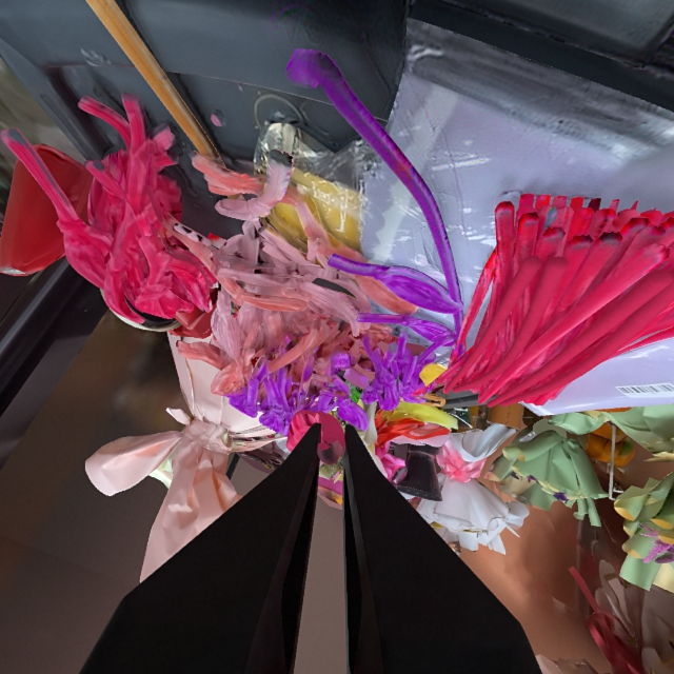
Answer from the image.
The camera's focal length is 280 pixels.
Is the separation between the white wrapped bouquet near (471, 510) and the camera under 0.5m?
no
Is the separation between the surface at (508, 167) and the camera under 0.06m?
no
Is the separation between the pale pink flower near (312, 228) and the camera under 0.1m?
no
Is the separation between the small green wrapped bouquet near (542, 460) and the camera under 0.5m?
no
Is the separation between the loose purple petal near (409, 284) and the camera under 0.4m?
yes
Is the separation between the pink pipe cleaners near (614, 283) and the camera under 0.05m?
no
